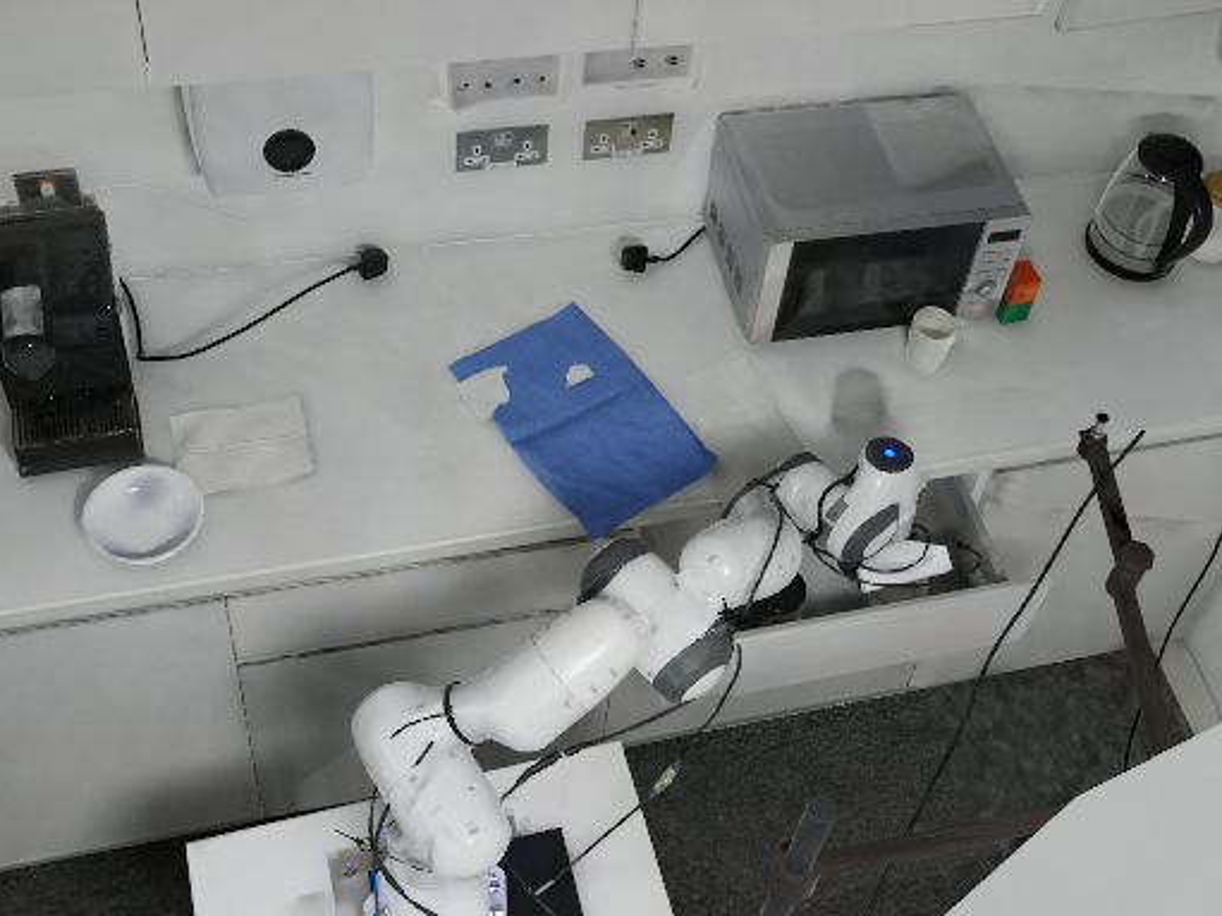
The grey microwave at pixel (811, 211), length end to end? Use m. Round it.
0.5
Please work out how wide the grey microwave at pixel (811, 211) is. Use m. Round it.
0.4
